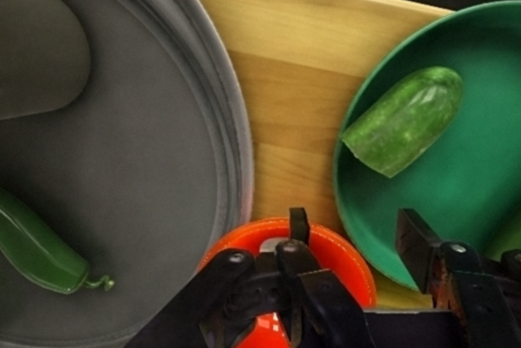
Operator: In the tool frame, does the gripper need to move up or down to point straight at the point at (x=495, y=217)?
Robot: down
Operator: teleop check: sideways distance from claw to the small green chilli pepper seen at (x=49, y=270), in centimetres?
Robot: 18.7 centimetres to the left
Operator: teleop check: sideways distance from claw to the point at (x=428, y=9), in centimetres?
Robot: 5.3 centimetres to the right
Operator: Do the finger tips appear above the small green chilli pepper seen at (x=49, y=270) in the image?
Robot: yes
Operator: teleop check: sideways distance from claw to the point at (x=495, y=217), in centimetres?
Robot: 11.5 centimetres to the right
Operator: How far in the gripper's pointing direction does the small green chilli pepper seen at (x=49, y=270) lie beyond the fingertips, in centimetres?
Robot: 4.3 centimetres
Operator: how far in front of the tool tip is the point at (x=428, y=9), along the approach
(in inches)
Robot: 2.8 inches
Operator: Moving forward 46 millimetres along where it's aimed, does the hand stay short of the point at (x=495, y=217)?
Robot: yes
